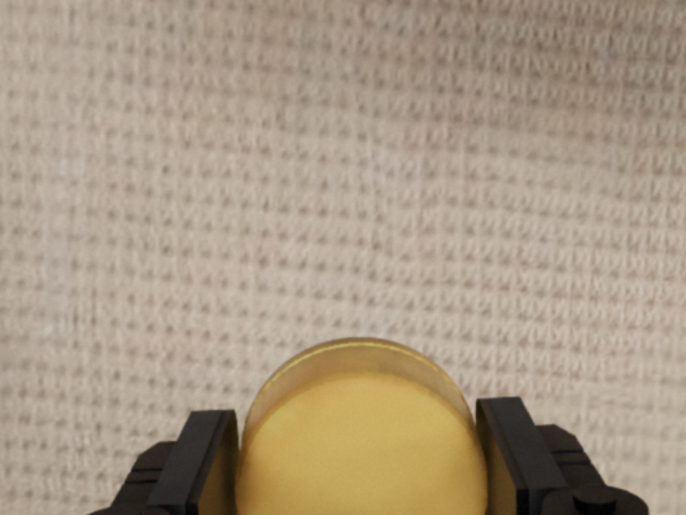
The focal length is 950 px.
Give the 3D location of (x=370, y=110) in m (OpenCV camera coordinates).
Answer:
(0.011, -0.060, 0.392)

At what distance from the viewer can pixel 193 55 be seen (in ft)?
1.271

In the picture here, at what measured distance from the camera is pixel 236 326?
408 mm

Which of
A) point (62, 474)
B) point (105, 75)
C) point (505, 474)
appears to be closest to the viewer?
point (505, 474)

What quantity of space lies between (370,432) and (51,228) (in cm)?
28.9

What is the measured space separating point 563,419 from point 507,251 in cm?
8.0

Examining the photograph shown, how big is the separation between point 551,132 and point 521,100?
0.019 metres

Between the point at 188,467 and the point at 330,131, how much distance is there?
27.5 centimetres

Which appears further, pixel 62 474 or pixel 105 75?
pixel 62 474

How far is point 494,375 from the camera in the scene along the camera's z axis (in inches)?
16.29

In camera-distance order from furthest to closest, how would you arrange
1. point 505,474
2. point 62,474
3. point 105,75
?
point 62,474, point 105,75, point 505,474

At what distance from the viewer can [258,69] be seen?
0.389 m

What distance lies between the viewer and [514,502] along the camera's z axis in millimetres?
121

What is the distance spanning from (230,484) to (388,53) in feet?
0.891

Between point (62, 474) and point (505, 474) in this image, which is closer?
point (505, 474)

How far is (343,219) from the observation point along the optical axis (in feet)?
1.313

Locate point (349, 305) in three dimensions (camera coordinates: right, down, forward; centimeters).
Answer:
(0.3, 2.0, 40.7)

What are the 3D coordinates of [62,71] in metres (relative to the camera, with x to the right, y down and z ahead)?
(-0.114, -0.075, 0.388)

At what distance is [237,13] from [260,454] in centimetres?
27.5

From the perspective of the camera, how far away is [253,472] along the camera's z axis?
144 mm

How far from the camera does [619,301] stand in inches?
16.13

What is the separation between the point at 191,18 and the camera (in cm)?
38.5

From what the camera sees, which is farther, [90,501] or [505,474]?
[90,501]
